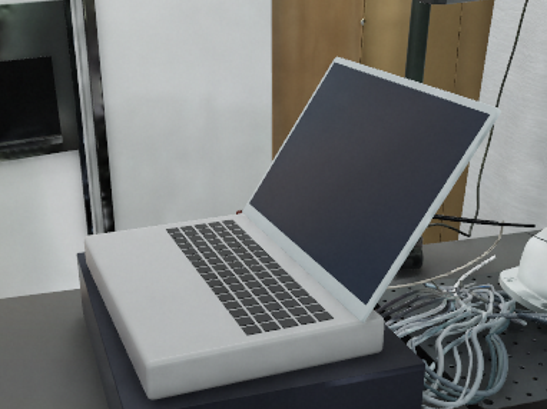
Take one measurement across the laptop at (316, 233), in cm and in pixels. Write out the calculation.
Physical size ≈ 41.6 cm
Opposite edges: (133, 365), (493, 107)
Apparent size = √((493 - 133)² + (365 - 107)²) = 443 px
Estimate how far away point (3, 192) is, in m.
1.910
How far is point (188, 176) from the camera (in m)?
2.106
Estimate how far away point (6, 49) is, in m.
1.779
